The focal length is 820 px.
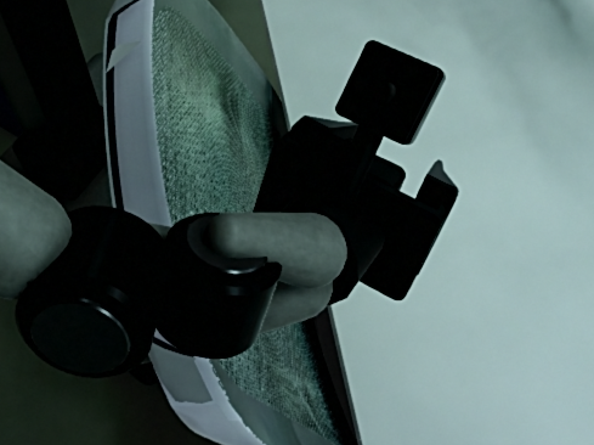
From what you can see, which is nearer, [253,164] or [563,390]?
[563,390]

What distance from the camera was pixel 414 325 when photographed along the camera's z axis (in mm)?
806

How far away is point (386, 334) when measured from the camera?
80.1 cm

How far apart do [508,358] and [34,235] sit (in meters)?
0.555

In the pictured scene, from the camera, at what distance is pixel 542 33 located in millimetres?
957

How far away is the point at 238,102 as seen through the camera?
2.757 feet

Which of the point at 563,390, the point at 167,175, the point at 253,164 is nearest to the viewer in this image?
the point at 167,175

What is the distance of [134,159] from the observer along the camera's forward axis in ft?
2.040

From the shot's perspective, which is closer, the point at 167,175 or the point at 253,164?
the point at 167,175

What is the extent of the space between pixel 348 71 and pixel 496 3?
19.5cm

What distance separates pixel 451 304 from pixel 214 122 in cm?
28.4

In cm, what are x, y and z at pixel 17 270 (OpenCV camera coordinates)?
(-12.2, 2.1, 34.7)

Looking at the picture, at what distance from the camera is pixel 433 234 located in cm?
46.2

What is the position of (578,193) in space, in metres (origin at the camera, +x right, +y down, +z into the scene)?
(0.277, -0.031, 0.872)

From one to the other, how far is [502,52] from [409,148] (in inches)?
6.49

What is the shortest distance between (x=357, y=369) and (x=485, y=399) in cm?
11.3

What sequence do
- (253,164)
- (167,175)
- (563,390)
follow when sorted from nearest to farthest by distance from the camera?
(167,175)
(563,390)
(253,164)

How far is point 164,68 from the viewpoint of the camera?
0.682m

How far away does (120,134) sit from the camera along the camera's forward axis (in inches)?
25.04

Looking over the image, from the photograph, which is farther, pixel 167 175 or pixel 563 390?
pixel 563 390

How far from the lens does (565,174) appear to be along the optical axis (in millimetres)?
881

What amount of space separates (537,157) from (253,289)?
1.899ft

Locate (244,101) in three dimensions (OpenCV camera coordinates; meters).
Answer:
(-0.056, -0.130, 0.879)
